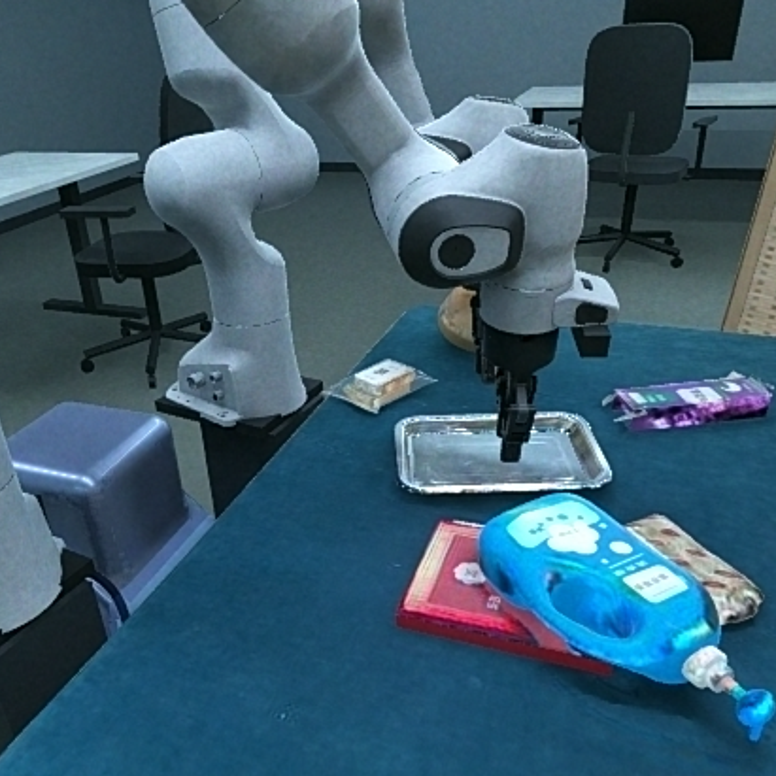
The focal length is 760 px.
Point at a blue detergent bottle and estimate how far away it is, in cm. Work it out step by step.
Location: (573, 571)
Endpoints: (496, 516), (696, 651)
Span in the image = sqrt((696 - 496)**2 + (651 - 516)**2) = 241 px
Real span ~ 21.2 cm
Distance from the camera = focal length * real span / span in the image = 760 * 21.2 / 241 = 66.9 cm
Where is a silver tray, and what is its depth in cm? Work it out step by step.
Location: (557, 438)
Endpoints: (394, 455), (600, 449)
Span in the image = sqrt((600 - 394)**2 + (455 - 449)**2) = 206 px
Real span ~ 26.3 cm
Distance from the camera = focal length * real span / span in the image = 760 * 26.3 / 206 = 97.0 cm
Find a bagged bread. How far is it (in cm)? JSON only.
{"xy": [393, 374], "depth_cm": 114.9}
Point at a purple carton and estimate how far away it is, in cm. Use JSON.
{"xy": [752, 393], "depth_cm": 104.9}
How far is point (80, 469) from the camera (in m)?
0.981
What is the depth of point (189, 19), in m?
0.888
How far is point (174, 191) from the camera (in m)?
0.911
